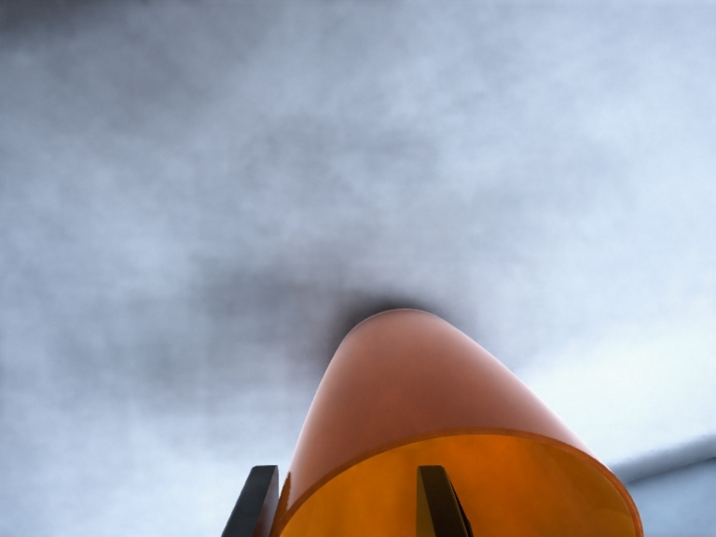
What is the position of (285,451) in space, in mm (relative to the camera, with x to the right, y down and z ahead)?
(-28, 71, 177)

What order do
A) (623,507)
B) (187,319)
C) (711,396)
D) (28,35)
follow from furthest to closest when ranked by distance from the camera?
(711,396), (187,319), (28,35), (623,507)

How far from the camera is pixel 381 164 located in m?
0.14

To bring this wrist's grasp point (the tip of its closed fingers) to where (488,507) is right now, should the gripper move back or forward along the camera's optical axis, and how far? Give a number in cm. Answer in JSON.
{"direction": "forward", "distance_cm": 2.4}

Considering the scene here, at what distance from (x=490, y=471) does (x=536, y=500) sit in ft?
0.06

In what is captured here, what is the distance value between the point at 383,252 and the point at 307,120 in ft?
0.16

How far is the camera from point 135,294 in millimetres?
151

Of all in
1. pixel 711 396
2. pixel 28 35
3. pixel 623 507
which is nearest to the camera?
pixel 623 507

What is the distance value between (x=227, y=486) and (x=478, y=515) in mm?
100

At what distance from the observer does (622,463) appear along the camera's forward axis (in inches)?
7.40

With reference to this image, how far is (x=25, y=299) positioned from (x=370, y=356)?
0.12 metres

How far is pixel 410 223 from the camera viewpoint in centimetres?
14.8

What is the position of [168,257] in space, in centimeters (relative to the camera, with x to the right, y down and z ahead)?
(-6.2, -0.3, 14.7)

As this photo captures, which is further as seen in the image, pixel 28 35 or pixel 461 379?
pixel 28 35

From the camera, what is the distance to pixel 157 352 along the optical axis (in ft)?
0.52

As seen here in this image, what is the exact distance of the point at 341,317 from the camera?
0.16m

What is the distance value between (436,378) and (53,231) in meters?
0.13

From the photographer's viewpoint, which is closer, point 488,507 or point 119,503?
point 488,507

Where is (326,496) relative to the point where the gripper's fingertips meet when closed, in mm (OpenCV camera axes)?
(-7, 9, 20)

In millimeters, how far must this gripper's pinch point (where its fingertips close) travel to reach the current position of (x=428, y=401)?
45

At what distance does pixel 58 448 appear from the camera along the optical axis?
17.1 centimetres

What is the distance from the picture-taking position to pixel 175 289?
151 millimetres

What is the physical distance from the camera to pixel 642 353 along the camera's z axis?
0.17 m

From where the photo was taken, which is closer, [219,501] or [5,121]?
[5,121]

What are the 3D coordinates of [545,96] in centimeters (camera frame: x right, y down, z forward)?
(5.6, -5.1, 13.6)

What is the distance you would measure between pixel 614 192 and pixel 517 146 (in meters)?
0.04

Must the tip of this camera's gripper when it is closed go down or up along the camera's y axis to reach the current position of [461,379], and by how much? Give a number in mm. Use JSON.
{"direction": "up", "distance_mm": 35}
